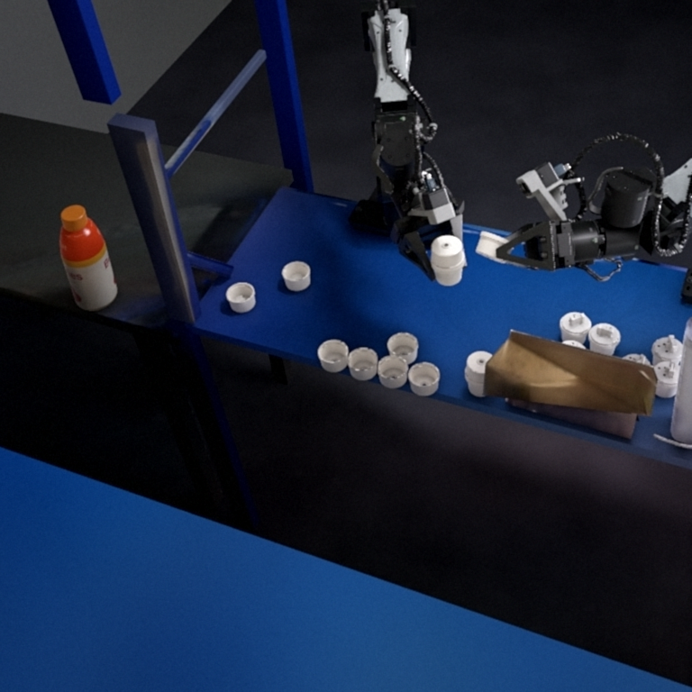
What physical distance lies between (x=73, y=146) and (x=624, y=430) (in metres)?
1.373

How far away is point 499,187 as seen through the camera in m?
2.905

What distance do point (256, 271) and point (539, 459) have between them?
92.4 centimetres

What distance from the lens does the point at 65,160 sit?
2.023 metres

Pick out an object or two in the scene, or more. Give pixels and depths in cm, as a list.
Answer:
- juice bottle (94, 268): 161.5 cm
- brown cardboard (570, 383): 134.2 cm
- white cup (484, 250): 125.1 cm

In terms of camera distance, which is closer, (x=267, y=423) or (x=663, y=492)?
(x=663, y=492)

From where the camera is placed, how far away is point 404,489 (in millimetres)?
2203

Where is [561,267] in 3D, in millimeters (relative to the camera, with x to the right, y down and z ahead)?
(300, -110, 1259)

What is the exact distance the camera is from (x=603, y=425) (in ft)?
4.565

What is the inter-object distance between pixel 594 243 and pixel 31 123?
4.749ft

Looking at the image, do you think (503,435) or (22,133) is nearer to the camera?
(22,133)

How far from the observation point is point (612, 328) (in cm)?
146.0

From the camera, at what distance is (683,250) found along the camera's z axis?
104.11 inches

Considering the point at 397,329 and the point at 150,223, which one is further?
the point at 397,329

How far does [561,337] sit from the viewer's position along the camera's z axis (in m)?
1.533

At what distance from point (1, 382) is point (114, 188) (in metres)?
0.894

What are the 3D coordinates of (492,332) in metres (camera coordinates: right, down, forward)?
(0.251, -0.022, 1.554)

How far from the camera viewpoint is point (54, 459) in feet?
7.748
